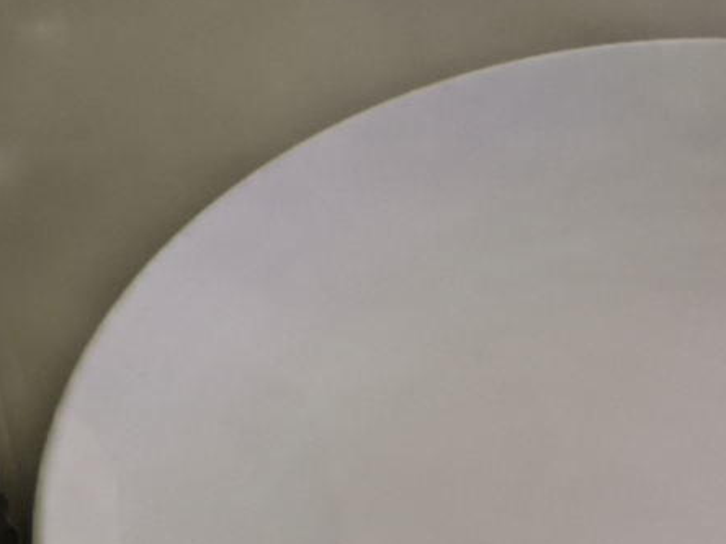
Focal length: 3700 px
Check whether the distance from the camera to the spot at pixel (218, 134) is below 90 cm. Yes or no? Yes.
distance from camera to the spot at pixel (594, 49)? Measure in centimeters. 47.0 cm.
distance from camera to the spot at pixel (385, 40)? Measure in centimeters. 50.2 cm.
Camera-to-spot at pixel (211, 211) range? Measure in centimeters. 46.0 cm.
Estimate depth: the spot at pixel (429, 25). Measure in centimeters. 50.3 cm.
Work out how far the spot at pixel (241, 59) is from the spot at pixel (385, 40). Measure in centimeters. 2.0 cm.
